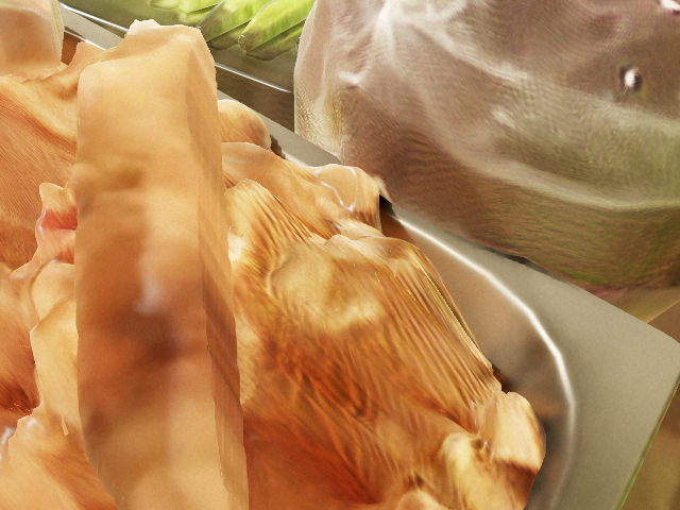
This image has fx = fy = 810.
Q: closer one? the chicken slice @ (158, 140) / the diced chicken @ (356, 251)
A: The chicken slice.
Q: Checking: how far is the surface at (421, 465) from my camera right now?
A: 7.6 inches.
Q: I'd like the distance from the camera to the surface at (334, 99).
A: 10.1 inches.
Q: Please give distance of the chicken slice @ (158, 140) from the diced chicken @ (356, 251).
A: 2.8 inches.
Q: What's the distance from my viewpoint to the surface at (184, 278)?
A: 5.1 inches.
